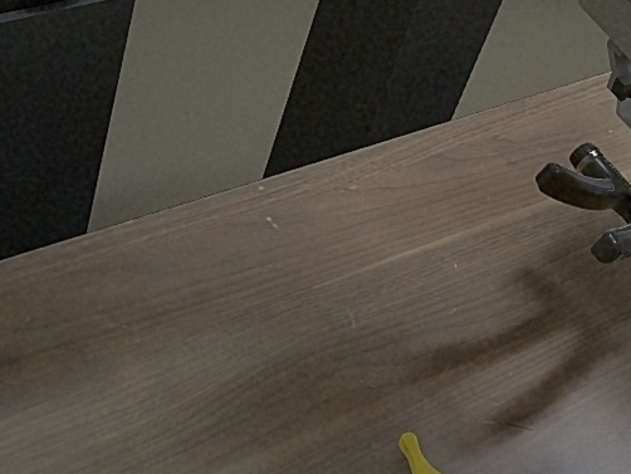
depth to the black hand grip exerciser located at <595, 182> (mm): 1033
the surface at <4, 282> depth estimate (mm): 1025
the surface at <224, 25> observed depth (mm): 2628
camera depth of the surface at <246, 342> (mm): 1041
